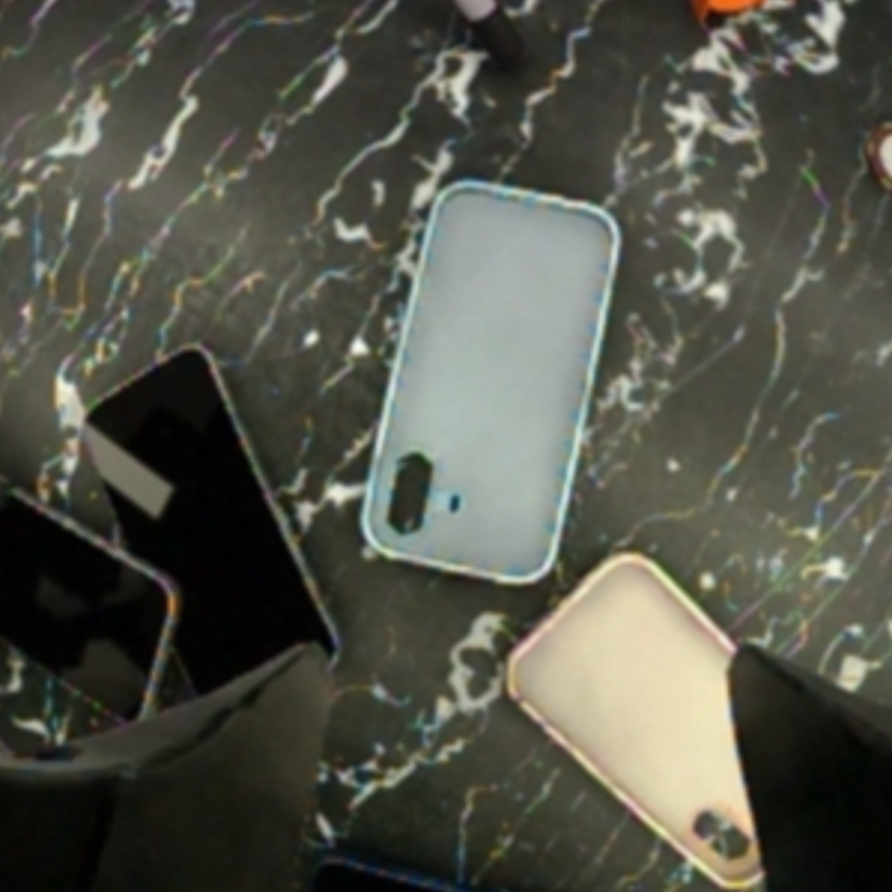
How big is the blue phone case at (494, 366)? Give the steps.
True size ≈ 15.6 cm
Endpoints: (451, 569), (532, 191)
Apparent size = √((532 − 451)² + (569 − 191)²) = 387 px
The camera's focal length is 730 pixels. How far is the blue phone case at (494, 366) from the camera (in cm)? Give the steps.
Depth = focal length × true size / apparent size = 730 × 15.6 / 387 = 29.4 cm
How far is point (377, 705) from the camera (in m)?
0.288
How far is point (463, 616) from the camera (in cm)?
28.7
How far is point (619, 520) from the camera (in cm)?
28.7
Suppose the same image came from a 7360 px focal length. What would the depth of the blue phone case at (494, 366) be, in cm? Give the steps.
Depth = focal length × true size / apparent size = 7360 × 15.6 / 387 = 296.7 cm
